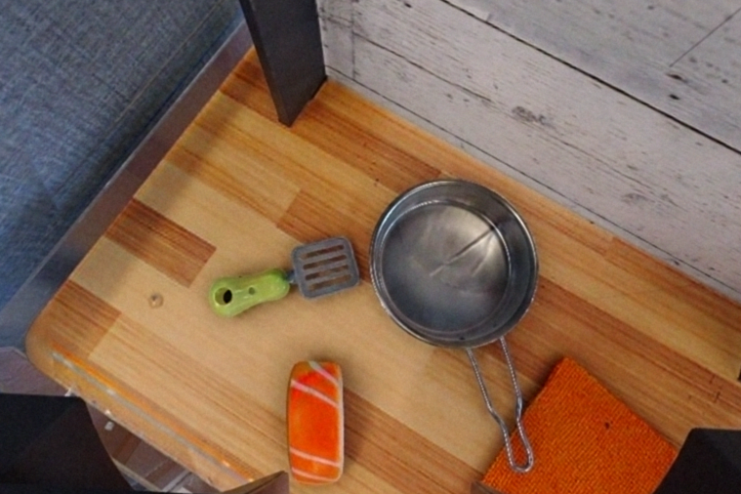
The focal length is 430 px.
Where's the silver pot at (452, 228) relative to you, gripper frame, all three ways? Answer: Right: 4.3 centimeters / up: 3.2 centimeters / forward: 16.0 centimeters.
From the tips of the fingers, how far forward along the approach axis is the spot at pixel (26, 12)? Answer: Approx. 13.3 centimeters.
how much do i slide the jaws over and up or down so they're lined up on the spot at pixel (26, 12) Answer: Left: 19.2 centimeters / up: 16.1 centimeters.
